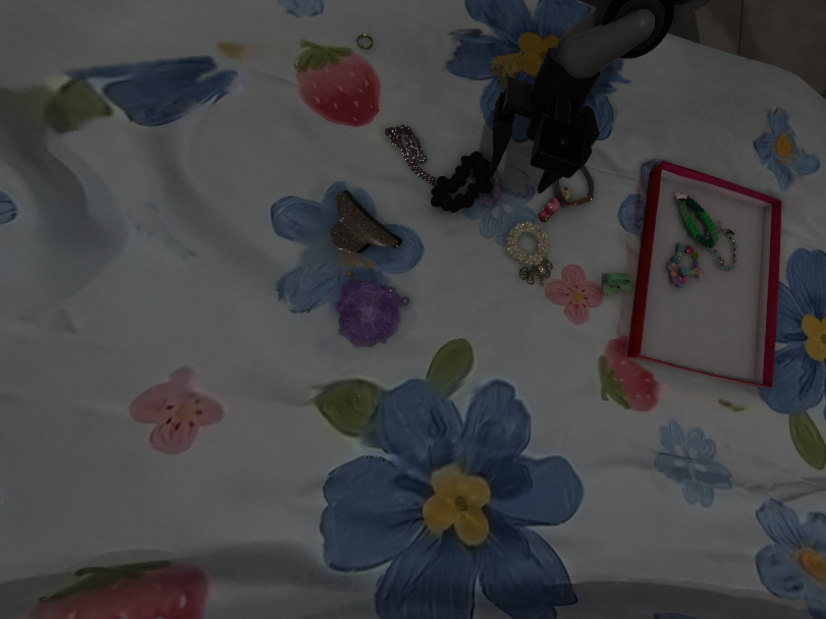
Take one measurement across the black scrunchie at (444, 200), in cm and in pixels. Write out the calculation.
Actual span ~ 8.8 cm
Edges: (438, 206), (488, 163)
Apparent span = sqrt((488 - 438)**2 + (206 - 163)**2) = 66 px
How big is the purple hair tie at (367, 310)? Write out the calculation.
Actual span ~ 7.9 cm
Edges: (353, 346), (379, 283)
Apparent span = sqrt((379 - 353)**2 + (346 - 283)**2) = 68 px
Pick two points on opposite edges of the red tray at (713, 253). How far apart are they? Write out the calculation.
Actual span ~ 29.6 cm
Edges: (699, 373), (722, 179)
Apparent span = sqrt((722 - 699)**2 + (373 - 179)**2) = 195 px
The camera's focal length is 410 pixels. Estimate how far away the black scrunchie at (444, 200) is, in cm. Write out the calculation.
Depth = focal length * actual span / apparent span = 410 * 8.8 / 66 = 54.7 cm
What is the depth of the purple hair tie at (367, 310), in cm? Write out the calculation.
Depth = focal length * actual span / apparent span = 410 * 7.9 / 68 = 47.6 cm
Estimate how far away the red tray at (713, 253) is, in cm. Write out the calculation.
Depth = focal length * actual span / apparent span = 410 * 29.6 / 195 = 62.2 cm
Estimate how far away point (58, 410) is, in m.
0.394
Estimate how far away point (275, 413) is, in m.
0.449
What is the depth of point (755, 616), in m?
0.431
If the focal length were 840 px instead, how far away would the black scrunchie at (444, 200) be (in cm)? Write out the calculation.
Depth = focal length * actual span / apparent span = 840 * 8.8 / 66 = 112.0 cm
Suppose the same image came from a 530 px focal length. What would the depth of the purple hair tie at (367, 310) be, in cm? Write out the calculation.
Depth = focal length * actual span / apparent span = 530 * 7.9 / 68 = 61.6 cm
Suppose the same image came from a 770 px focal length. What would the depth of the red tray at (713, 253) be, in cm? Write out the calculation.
Depth = focal length * actual span / apparent span = 770 * 29.6 / 195 = 116.9 cm
